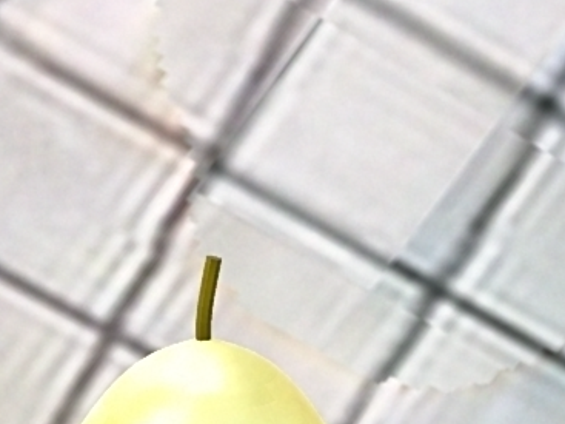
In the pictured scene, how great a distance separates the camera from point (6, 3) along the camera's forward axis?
183 mm

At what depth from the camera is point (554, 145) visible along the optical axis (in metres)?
0.194

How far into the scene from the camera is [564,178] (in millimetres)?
195

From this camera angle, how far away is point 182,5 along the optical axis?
7.29 inches

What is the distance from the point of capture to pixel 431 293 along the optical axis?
197 mm

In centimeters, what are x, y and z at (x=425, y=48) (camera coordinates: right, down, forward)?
(2.5, -2.9, 18.9)

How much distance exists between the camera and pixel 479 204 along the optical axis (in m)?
0.195

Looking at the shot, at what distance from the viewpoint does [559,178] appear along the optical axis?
7.67 inches

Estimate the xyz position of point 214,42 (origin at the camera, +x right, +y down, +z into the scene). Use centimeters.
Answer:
(-1.2, -3.0, 18.7)

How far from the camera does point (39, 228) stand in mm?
190

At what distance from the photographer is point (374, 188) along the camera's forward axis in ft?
0.633

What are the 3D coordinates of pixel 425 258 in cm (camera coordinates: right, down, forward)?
(2.6, 0.9, 19.6)

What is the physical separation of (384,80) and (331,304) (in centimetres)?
4.2
